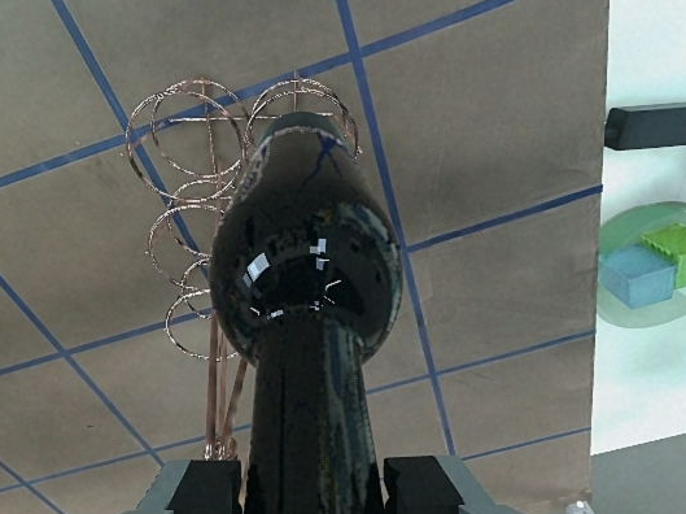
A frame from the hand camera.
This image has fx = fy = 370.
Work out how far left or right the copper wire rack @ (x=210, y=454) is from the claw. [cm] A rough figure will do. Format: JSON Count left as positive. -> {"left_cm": 3}
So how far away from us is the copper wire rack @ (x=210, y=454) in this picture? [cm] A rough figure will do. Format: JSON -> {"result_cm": 12}
